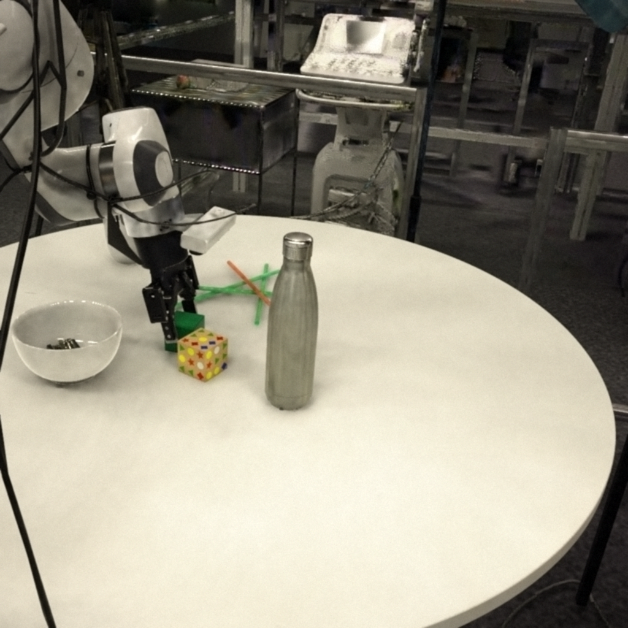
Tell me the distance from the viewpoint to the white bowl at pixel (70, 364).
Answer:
39.1 inches
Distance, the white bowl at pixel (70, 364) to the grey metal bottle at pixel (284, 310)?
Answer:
12.2 inches
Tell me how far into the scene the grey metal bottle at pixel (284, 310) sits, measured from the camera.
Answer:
37.4 inches
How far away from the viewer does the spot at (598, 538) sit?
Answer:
62.3 inches
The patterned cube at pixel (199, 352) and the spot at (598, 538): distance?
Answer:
41.1 inches
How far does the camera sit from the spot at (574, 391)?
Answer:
44.2 inches
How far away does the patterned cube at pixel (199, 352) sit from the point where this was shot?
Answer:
41.6 inches
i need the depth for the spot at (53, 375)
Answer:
39.6 inches
